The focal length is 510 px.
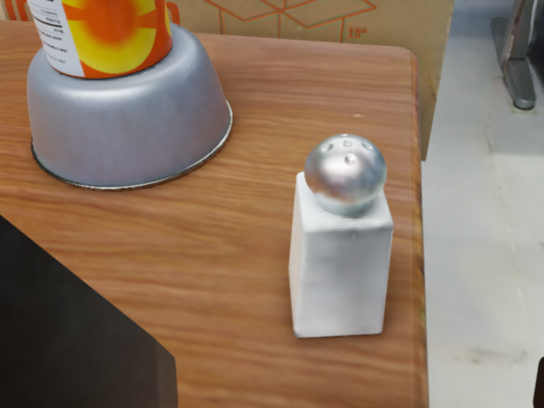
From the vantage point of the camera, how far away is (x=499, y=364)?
1005mm

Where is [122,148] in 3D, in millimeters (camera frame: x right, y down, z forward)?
(-74, -28, 252)

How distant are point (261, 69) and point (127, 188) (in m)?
0.141

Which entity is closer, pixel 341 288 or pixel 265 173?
pixel 341 288

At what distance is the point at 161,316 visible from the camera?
0.207 metres

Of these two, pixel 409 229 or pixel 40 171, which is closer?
pixel 409 229

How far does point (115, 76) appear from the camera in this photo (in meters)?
0.246

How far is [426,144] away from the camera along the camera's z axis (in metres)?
0.446

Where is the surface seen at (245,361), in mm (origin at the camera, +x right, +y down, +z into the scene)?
(-10, 60, 192)

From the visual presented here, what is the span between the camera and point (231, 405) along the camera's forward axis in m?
0.179

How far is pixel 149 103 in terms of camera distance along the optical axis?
0.247 meters

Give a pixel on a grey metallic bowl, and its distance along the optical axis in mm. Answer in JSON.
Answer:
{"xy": [139, 119], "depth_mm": 248}

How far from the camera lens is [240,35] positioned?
1.389ft

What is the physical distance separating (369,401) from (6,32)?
1.283ft

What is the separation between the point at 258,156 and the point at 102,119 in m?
0.084

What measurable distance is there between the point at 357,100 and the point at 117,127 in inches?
5.97

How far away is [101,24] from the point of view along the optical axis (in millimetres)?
229

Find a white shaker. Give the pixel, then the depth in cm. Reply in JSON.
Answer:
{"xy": [325, 270], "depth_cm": 17.2}
